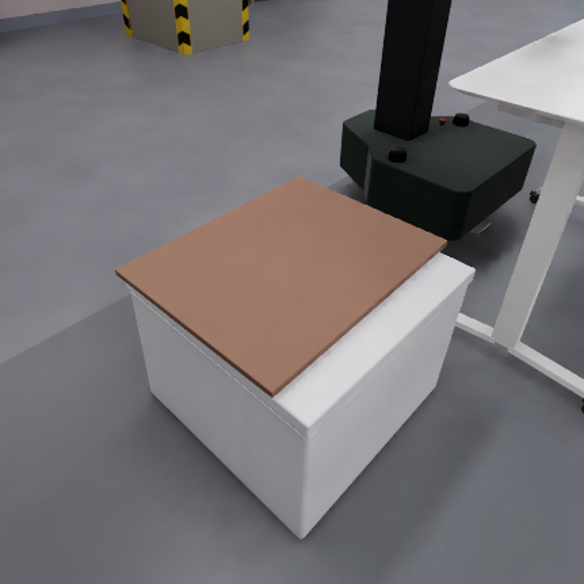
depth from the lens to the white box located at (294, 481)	1025 millimetres
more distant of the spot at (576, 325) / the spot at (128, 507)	the spot at (576, 325)
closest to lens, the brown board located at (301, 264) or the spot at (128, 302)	the brown board located at (301, 264)
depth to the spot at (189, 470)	1278 millimetres
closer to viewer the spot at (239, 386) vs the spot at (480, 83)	the spot at (239, 386)
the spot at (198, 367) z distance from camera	1108 millimetres
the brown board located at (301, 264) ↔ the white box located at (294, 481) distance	455 millimetres
